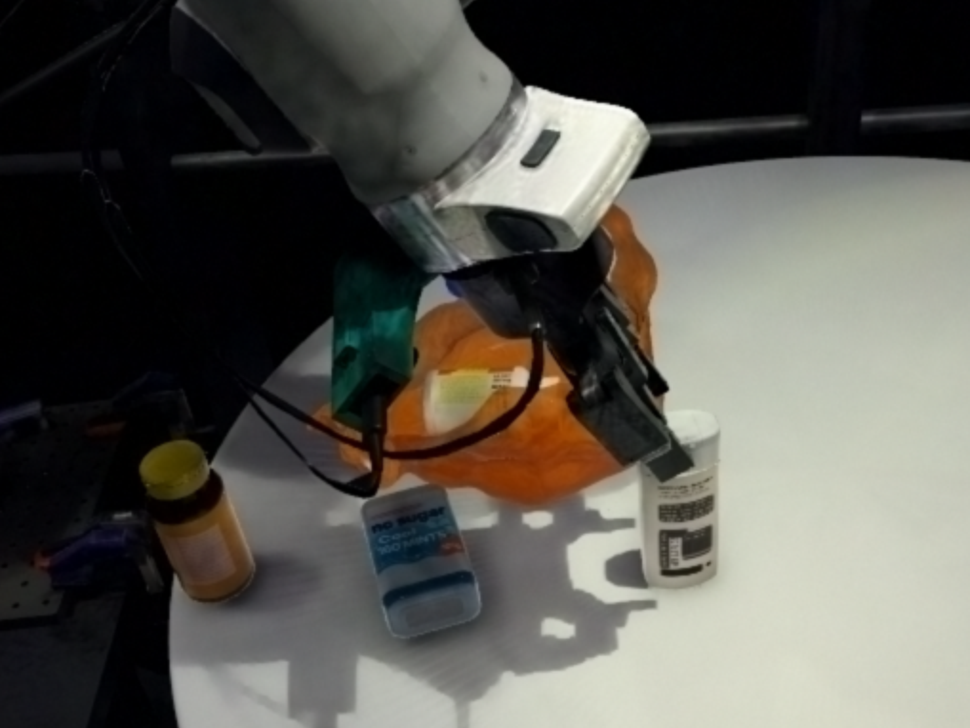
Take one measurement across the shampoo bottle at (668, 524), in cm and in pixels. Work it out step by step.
Actual span ≈ 4.6 cm
Edge pixels: (640, 525), (718, 523)
Apparent span = √((718 − 640)² + (525 − 523)²) = 78 px
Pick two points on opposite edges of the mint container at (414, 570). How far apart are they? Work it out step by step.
Actual span ≈ 5.7 cm
Edge pixels: (373, 571), (464, 548)
Apparent span = √((464 − 373)² + (571 − 548)²) = 94 px
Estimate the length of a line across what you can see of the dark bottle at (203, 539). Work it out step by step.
Actual span ≈ 4.9 cm
Edge pixels: (166, 554), (239, 525)
Apparent span = √((239 − 166)² + (554 − 525)²) = 79 px
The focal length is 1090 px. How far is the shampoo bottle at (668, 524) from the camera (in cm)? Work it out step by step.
Distance = focal length × actual span / apparent span = 1090 × 4.6 / 78 = 64.3 cm
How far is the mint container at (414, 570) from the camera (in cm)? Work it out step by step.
Distance = focal length × actual span / apparent span = 1090 × 5.7 / 94 = 66.1 cm
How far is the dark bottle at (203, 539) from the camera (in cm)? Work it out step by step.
Distance = focal length × actual span / apparent span = 1090 × 4.9 / 79 = 67.6 cm
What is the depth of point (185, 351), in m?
1.199
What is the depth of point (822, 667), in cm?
61.3
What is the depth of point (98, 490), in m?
0.996
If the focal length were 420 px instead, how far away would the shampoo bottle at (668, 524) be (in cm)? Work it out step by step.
Distance = focal length × actual span / apparent span = 420 × 4.6 / 78 = 24.8 cm
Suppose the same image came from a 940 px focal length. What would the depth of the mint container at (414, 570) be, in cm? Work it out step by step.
Distance = focal length × actual span / apparent span = 940 × 5.7 / 94 = 57.0 cm
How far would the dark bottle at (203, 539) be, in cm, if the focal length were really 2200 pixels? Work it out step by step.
Distance = focal length × actual span / apparent span = 2200 × 4.9 / 79 = 136.5 cm
